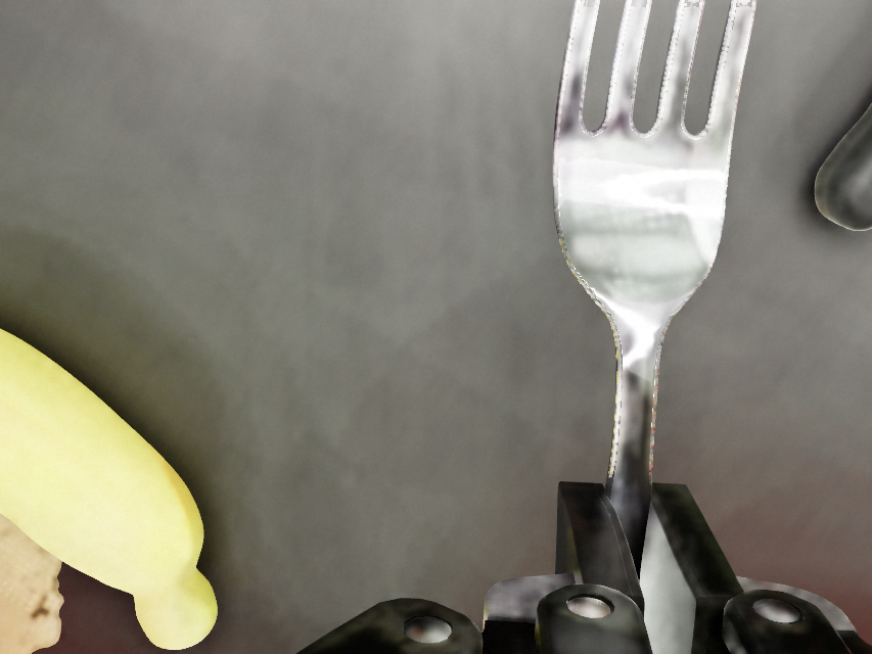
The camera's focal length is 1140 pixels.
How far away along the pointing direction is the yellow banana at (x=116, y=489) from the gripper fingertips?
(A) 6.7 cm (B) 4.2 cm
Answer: (B) 4.2 cm
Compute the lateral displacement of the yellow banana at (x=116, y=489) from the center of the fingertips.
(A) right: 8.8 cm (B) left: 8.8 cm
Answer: (B) left: 8.8 cm
